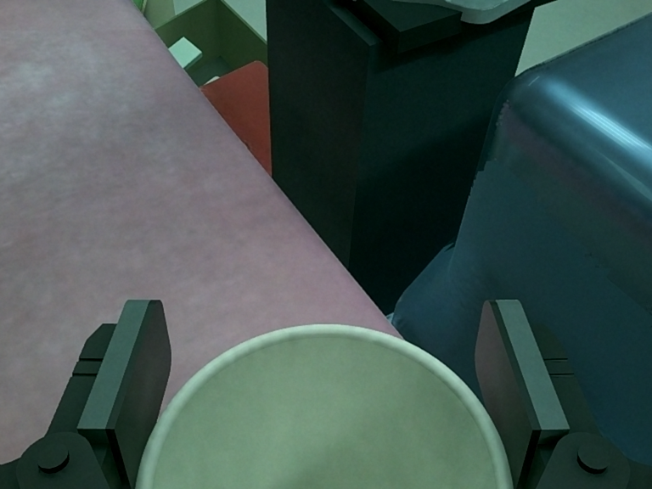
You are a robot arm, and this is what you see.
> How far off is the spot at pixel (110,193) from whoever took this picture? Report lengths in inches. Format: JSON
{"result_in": 12.9}
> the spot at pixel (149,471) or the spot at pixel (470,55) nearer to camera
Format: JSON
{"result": "spot at pixel (149,471)"}
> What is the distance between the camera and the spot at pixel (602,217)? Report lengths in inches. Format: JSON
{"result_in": 13.7}
